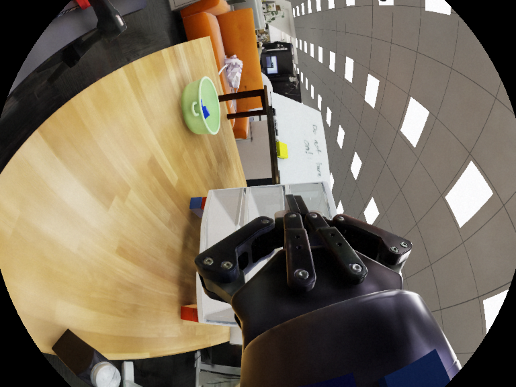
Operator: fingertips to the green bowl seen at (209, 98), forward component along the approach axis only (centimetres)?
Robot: 38.7 cm
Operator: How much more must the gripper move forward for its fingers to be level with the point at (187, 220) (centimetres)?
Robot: 18.2 cm
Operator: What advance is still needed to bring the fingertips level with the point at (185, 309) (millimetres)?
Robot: 31 mm
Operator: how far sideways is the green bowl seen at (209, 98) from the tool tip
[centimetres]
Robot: Left by 17.2 cm
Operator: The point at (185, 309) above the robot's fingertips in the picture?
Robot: No
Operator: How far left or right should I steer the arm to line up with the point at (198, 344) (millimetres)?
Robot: Left by 174 mm
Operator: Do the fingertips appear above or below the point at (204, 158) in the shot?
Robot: Below
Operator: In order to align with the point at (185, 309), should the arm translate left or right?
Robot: Left
